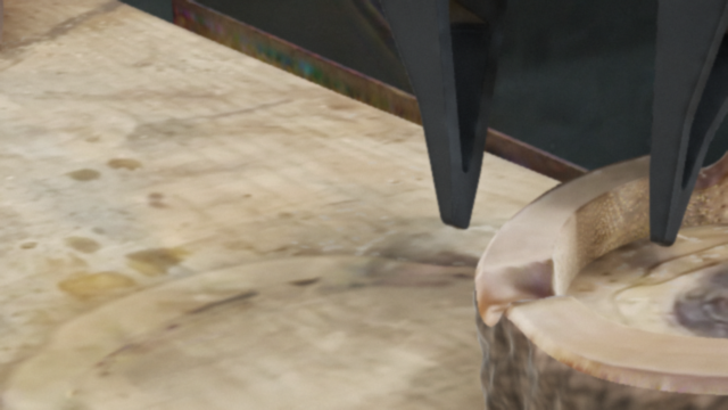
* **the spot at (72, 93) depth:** 32.6 inches
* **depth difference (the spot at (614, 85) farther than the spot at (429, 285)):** 64.1 inches
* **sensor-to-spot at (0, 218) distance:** 26.6 inches
